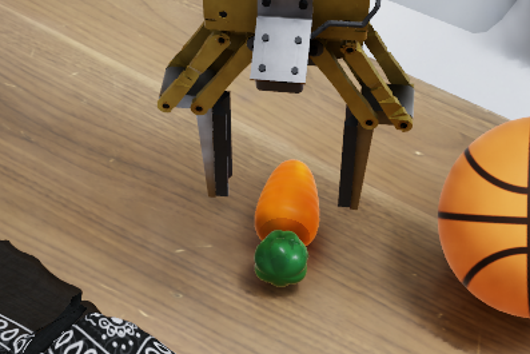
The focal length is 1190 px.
Q: Checking: how far is the orange carrot from my camera right now, in cm? No need to be exact. Say it as you would aloud.
A: seventy-two centimetres
Q: Determine the physical width of the orange carrot. Give it in cm. No need to be exact. Say it as you would aloud.
A: four centimetres
